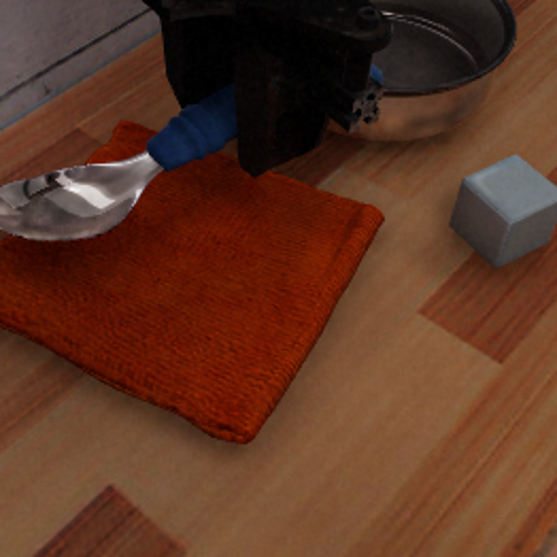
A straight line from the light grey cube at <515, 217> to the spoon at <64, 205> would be fourteen centimetres long.
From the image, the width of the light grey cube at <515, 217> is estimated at four centimetres.
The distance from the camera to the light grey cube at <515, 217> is twenty-nine centimetres.
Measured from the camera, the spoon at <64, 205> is twenty-six centimetres away.
